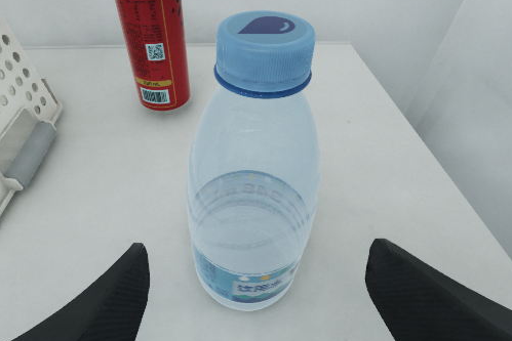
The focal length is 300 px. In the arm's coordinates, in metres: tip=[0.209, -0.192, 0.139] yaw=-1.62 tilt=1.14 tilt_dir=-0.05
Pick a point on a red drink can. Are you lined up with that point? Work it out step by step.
Red drink can: at (155, 43)
Going straight down, the gripper lands at: (247, 329)
Gap right in the picture: about -0.076 m
Gap up in the picture: about 0.204 m
Picture right, in the arm's axes = (cos(yaw), sin(yaw)) = (cos(-1.62), sin(-1.62)) = (-0.049, -0.999)
Picture up, in the arm's axes = (-sin(yaw), cos(yaw)) = (0.999, -0.049)
Move = gap right * picture right + gap up * picture up = -0.076 * (-0.049, -0.999) + 0.204 * (0.999, -0.049) = (0.208, 0.066) m
New position = tip + move = (0.209, -0.192) + (0.208, 0.066) = (0.417, -0.126) m
Length of the move = sqrt(0.208^2 + 0.066^2) = 0.218 m
Lined up (within 0.02 m)? 0.218 >= 0.02, so no
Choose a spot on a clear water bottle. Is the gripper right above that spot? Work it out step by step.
Clear water bottle: at (249, 267)
Going straight down, the gripper lands at: (247, 329)
Gap right in the picture: about -0.001 m
Gap up in the picture: about 0.006 m
Picture right, in the arm's axes = (cos(yaw), sin(yaw)) = (cos(-1.62), sin(-1.62)) = (-0.049, -0.999)
Picture up, in the arm's axes = (-sin(yaw), cos(yaw)) = (0.999, -0.049)
Move = gap right * picture right + gap up * picture up = -0.001 * (-0.049, -0.999) + 0.006 * (0.999, -0.049) = (0.006, 0.001) m
New position = tip + move = (0.209, -0.192) + (0.006, 0.001) = (0.215, -0.191) m
Length of the move = sqrt(0.006^2 + 0.001^2) = 0.006 m
Lined up (within 0.02 m)? 0.006 < 0.02, so yes
